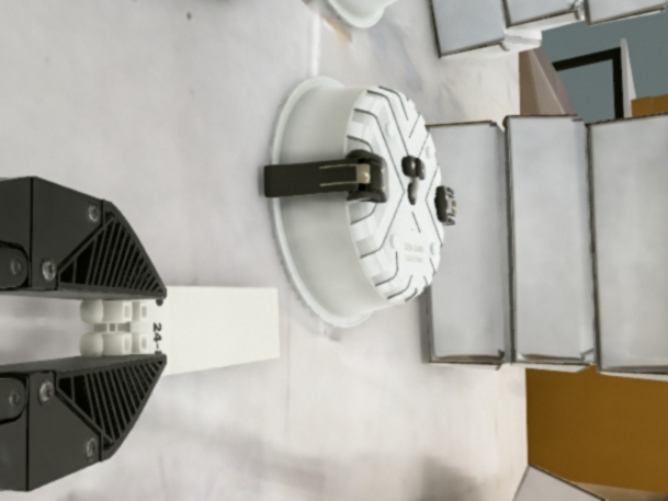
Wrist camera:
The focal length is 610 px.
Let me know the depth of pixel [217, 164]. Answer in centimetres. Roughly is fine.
30 centimetres
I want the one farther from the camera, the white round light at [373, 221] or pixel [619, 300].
pixel [619, 300]
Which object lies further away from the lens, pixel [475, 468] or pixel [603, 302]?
pixel [475, 468]
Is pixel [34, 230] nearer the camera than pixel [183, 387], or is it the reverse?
pixel [34, 230]
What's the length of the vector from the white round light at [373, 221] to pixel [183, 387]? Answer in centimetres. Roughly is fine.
13 centimetres
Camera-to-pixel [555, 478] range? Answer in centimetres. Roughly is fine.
44 centimetres
